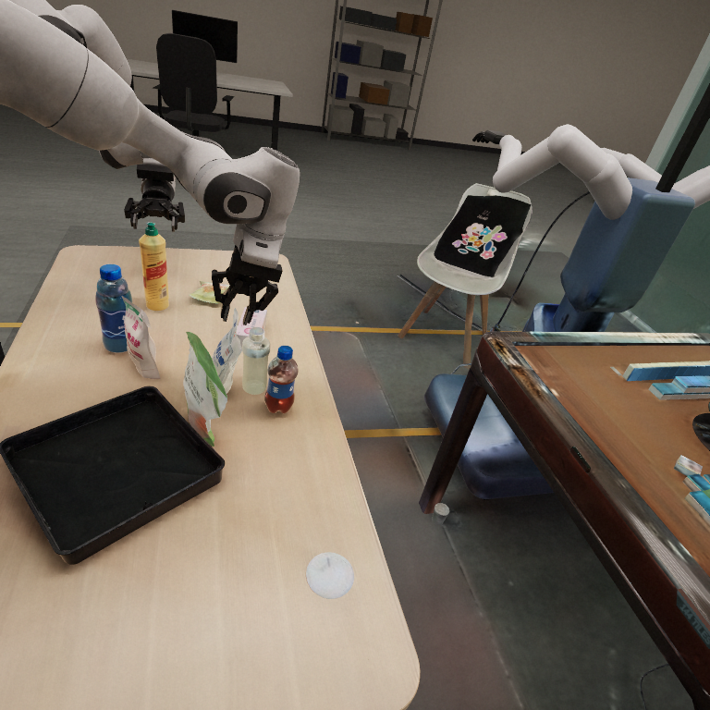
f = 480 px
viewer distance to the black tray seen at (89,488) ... 809 millimeters
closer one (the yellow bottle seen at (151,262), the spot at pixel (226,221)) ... the spot at pixel (226,221)
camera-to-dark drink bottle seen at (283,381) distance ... 970 millimeters
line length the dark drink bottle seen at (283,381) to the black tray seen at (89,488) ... 384 millimeters
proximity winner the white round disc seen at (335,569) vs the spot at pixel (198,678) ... the spot at pixel (198,678)
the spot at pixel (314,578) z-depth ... 748 millimeters
